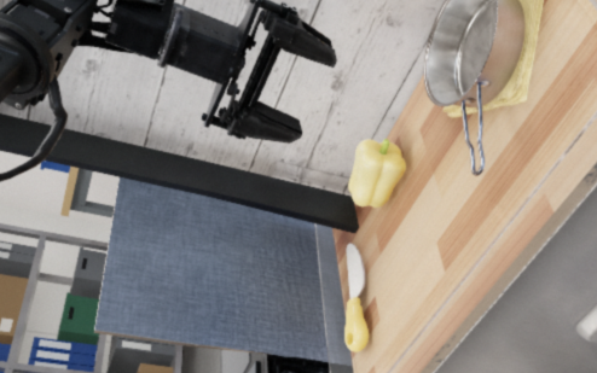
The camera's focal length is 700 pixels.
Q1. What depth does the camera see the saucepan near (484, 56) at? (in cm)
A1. The depth is 53.5 cm.

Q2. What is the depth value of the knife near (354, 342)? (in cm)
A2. Depth: 62.5 cm.

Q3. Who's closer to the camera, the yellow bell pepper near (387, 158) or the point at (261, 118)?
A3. That's the point at (261, 118).

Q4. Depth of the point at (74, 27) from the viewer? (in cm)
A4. The depth is 41.5 cm.

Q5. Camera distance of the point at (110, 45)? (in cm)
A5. 46.3 cm.

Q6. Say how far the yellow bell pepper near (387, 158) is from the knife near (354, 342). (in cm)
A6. roughly 16.9 cm

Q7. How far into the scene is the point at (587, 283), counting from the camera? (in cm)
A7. I'd say 51.3 cm.

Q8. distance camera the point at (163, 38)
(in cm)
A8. 45.0 cm or so.

